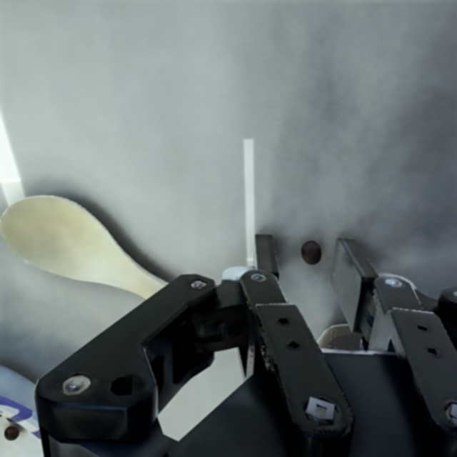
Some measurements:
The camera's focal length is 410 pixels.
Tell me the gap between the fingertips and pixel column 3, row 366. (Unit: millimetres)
157 mm.
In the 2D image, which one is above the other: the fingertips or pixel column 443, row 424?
The fingertips.
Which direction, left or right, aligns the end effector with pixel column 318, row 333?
Right.
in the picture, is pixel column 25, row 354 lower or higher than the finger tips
Lower.
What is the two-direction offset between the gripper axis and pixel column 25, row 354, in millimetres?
Left: 133 mm, then down: 60 mm.
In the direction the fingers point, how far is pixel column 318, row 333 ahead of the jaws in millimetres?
6 mm.
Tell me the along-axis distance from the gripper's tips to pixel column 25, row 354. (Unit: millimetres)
10 mm.
